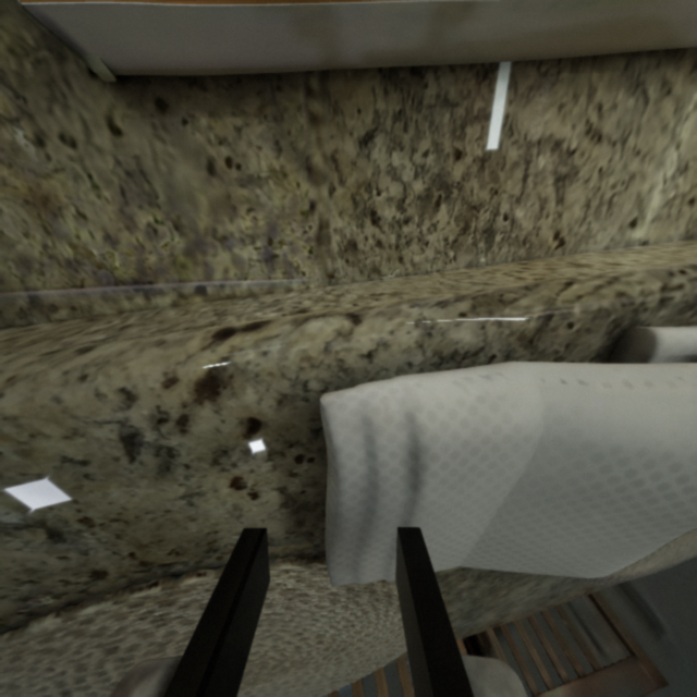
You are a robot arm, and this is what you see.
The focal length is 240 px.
- Euclidean distance the point at (x=63, y=72) to the chair at (x=637, y=670) (inches): 54
- the point at (x=63, y=72) distance from lens (inches): 5
- the point at (x=273, y=247)–the point at (x=532, y=327) distance (inches): 6
- camera range to the chair at (x=637, y=670) (inches): 24
